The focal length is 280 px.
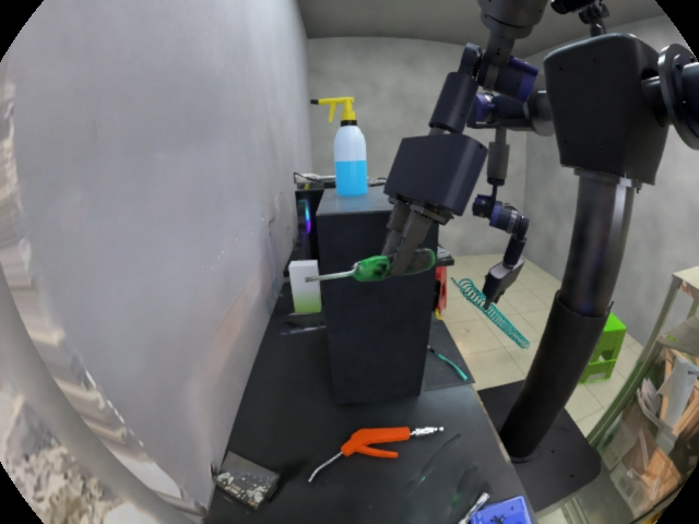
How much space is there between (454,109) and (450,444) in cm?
61.0

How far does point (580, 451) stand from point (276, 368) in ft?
3.63

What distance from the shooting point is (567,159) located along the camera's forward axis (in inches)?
16.69

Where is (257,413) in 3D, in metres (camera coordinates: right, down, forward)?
(-0.223, 0.366, 0.578)

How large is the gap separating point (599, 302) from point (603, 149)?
0.32 metres

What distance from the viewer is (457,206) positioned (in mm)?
273

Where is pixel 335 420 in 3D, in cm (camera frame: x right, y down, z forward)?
(-3.1, 36.3, 56.2)

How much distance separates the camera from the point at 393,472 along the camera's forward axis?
1.406 feet

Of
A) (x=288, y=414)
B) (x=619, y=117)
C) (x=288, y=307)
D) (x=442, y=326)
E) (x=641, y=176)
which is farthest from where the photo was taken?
(x=288, y=307)

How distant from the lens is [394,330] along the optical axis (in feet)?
1.72

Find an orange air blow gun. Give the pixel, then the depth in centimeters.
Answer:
[375,437], 49.5 centimeters

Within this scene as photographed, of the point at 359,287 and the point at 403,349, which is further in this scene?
the point at 403,349

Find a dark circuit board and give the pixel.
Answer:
(245, 487)

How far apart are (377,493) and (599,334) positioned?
1.934 ft

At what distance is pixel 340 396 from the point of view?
589 millimetres

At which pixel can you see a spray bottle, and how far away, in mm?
(345, 152), 556 mm

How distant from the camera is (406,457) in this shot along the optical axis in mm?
457

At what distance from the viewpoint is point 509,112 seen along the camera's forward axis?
614 mm

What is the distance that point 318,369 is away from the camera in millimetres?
730

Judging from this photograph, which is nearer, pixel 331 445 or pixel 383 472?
pixel 383 472
